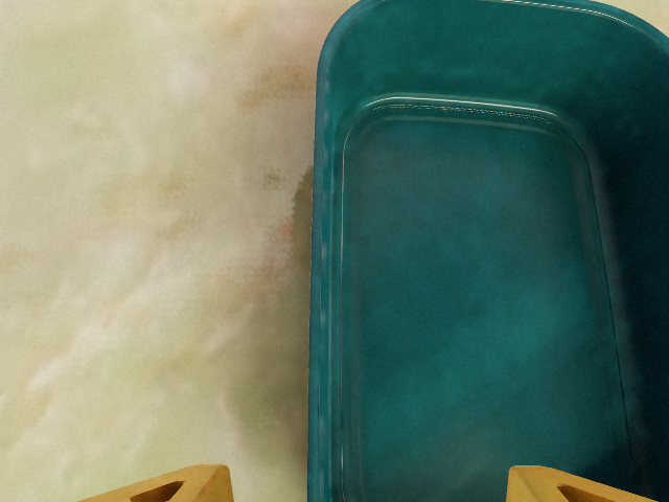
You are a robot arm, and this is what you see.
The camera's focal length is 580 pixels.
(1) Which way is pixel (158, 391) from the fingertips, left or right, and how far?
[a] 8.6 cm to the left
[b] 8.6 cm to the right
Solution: [a] 8.6 cm to the left
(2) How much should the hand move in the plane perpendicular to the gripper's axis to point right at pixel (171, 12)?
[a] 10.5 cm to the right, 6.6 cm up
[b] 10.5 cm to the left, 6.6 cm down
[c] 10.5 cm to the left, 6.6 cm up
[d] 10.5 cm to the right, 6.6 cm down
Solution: [c] 10.5 cm to the left, 6.6 cm up
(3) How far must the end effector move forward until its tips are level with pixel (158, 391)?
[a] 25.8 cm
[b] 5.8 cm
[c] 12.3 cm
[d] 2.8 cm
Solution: [c] 12.3 cm
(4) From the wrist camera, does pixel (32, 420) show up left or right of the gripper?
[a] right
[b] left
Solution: [b] left
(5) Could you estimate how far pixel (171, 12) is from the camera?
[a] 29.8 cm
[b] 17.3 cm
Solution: [a] 29.8 cm
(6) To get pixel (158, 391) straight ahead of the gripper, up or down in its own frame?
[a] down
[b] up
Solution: [a] down
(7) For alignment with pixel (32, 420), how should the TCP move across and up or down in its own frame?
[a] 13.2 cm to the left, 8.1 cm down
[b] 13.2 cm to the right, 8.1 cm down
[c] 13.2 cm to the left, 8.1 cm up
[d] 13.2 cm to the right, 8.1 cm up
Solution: [a] 13.2 cm to the left, 8.1 cm down
